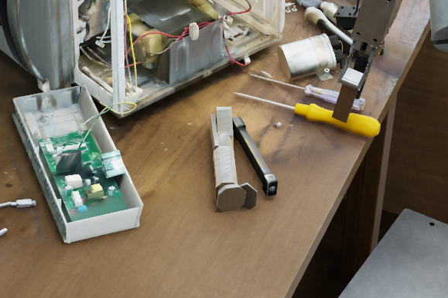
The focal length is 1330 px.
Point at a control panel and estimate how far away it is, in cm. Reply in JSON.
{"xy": [91, 190], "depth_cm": 167.3}
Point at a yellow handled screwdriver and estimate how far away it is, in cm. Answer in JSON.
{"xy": [373, 126], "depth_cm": 181.9}
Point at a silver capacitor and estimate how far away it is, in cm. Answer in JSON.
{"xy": [310, 62], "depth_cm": 192.0}
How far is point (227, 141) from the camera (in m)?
1.766
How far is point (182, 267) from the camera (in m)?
1.622
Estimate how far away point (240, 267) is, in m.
1.627
